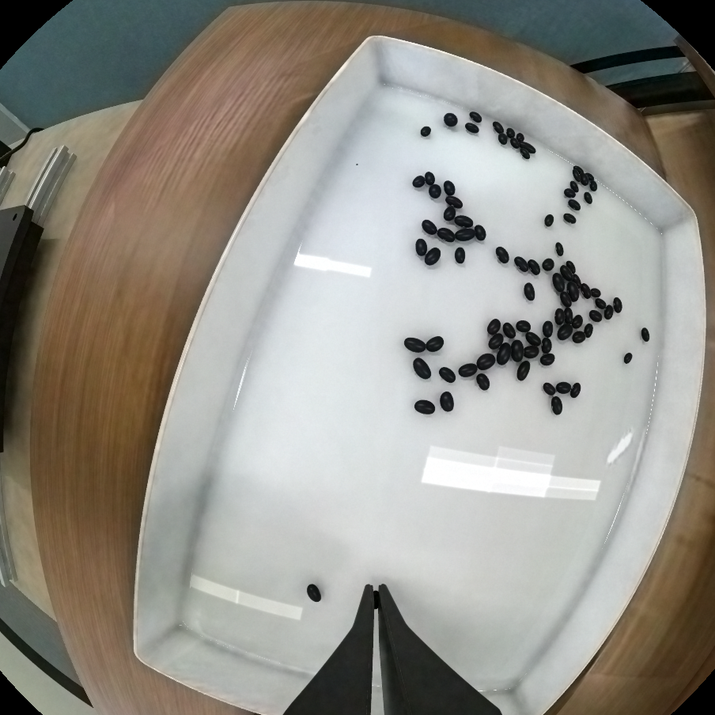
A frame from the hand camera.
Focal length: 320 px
The spot at pixel (599, 507) — depth?
13.3 cm.

Based on this photo, what's the distance between the spot at pixel (599, 507) and the spot at pixel (301, 59)?
35.0 cm.

Does the gap between the lens and the spot at pixel (452, 465) exceed 6 cm?
Yes.

Determine the distance from the spot at pixel (447, 337) to the spot at pixel (119, 418).
16.9 cm.

Camera-wise, the spot at pixel (671, 387) or the spot at pixel (301, 59), which is closer?
The spot at pixel (671, 387).

Tell me the distance between the camera and the spot at pixel (119, 418).
13.4 cm.

Please give distance of the spot at pixel (639, 365) from the spot at pixel (671, 387).
2.8 cm.

What is the distance between the camera and the spot at pixel (639, 365)?
14.2 cm.

